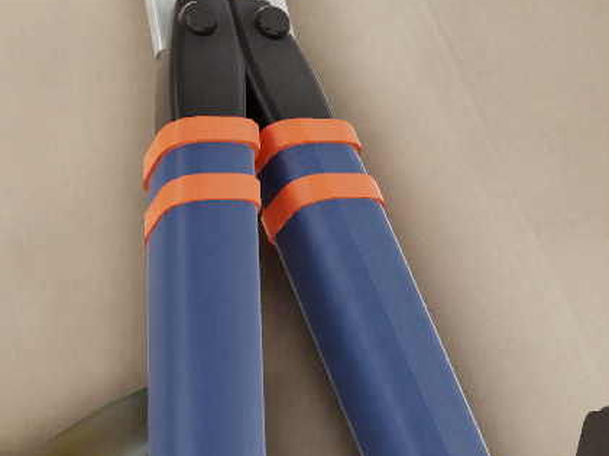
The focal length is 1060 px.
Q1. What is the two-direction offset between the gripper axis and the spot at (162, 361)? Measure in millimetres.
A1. Left by 4 millimetres, then down by 40 millimetres

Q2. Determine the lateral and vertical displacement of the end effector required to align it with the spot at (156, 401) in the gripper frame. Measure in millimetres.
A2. Left by 5 millimetres, then down by 46 millimetres

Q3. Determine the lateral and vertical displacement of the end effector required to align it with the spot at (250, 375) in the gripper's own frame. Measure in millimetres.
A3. Right by 10 millimetres, then down by 40 millimetres

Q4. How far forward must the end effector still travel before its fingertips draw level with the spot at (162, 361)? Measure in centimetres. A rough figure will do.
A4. About 6 centimetres

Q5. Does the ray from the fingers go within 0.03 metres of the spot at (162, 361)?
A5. No

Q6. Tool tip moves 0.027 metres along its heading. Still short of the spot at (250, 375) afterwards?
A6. Yes

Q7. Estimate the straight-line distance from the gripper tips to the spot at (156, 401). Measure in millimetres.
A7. About 77 millimetres

